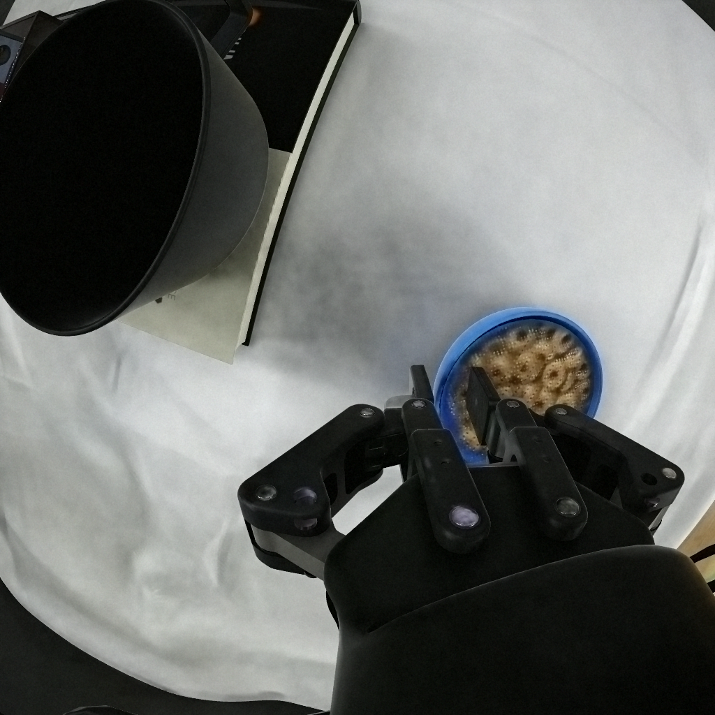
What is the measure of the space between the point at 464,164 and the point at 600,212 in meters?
0.09

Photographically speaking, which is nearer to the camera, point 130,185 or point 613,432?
point 613,432

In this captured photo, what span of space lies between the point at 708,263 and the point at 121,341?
43.9cm

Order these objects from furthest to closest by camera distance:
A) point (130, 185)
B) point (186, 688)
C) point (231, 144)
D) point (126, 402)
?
point (186, 688) > point (126, 402) > point (130, 185) > point (231, 144)

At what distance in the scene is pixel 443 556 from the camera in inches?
2.54

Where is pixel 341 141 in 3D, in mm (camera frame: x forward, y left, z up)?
(167, 9, 117)

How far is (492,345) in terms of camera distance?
0.17 metres

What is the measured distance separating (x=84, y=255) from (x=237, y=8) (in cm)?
14.2

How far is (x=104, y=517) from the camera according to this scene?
28.3cm

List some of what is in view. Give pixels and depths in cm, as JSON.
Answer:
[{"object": "black cup", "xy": [93, 216], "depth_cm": 15.0}]

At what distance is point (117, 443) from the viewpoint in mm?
245

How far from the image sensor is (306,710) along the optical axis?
0.31m

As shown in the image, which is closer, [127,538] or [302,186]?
[302,186]

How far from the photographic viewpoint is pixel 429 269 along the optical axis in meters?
0.19

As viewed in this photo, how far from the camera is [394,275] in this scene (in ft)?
0.63

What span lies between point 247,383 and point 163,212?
116 mm

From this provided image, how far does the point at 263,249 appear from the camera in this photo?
17.7 centimetres

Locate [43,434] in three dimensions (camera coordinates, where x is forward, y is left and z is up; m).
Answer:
(0.254, 0.320, -0.079)
